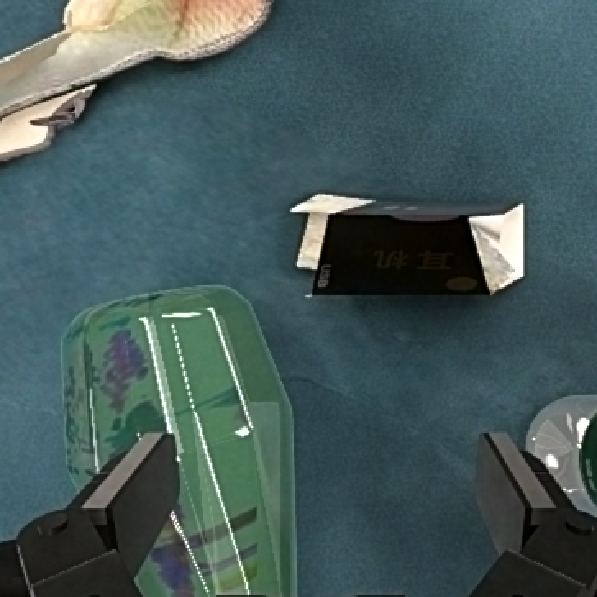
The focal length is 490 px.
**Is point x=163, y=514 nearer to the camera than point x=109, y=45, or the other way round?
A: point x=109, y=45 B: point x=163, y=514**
B

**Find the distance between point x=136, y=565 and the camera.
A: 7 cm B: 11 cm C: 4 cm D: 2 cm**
B

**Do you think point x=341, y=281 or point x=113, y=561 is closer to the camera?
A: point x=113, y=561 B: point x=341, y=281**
A

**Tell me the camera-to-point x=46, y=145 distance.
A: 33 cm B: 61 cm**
A

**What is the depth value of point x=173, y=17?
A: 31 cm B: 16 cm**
A

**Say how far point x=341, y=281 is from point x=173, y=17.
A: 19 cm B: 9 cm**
A

